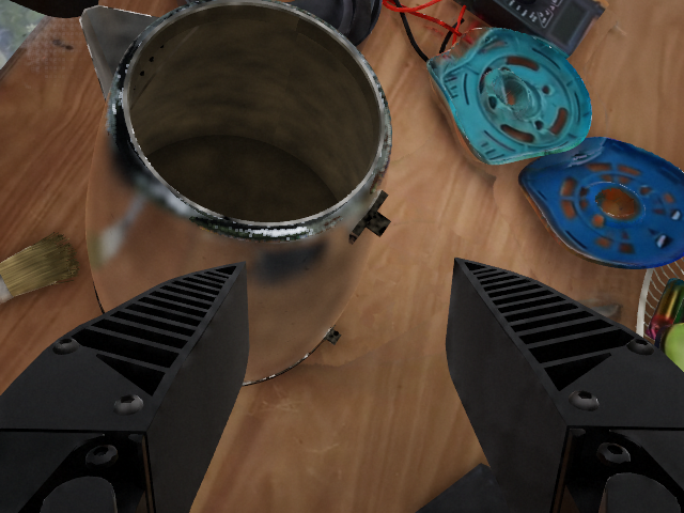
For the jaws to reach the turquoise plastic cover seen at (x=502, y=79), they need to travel 12.7 centimeters right, 3.5 centimeters up and 34.4 centimeters forward.
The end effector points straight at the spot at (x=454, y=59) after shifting 8.7 centimeters right and 5.0 centimeters up.
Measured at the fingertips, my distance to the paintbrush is 25.3 centimeters.
